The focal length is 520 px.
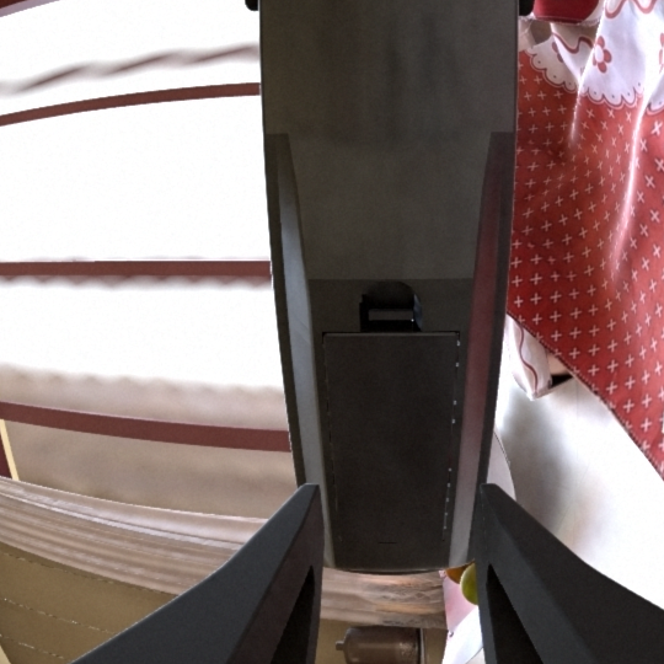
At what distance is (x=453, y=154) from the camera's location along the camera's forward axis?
85 mm

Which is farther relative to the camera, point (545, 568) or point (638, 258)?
point (638, 258)

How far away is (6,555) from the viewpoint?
4.677 ft

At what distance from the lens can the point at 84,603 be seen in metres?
1.438

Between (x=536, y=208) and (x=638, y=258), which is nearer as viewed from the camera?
(x=638, y=258)

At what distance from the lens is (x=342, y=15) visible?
7.7 cm

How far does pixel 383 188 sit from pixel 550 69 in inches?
14.51

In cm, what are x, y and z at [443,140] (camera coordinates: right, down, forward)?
(1.9, -3.4, 8.5)

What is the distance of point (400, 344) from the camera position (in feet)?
0.300

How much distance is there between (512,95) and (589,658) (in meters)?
0.087

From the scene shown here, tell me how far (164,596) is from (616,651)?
5.333ft

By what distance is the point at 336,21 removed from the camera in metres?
0.078

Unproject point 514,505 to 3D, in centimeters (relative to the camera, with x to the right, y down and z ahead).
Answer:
(2.8, 2.7, 7.4)

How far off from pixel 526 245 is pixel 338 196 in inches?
12.60

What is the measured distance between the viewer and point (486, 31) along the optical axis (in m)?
0.077

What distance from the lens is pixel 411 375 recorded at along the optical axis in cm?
9.4
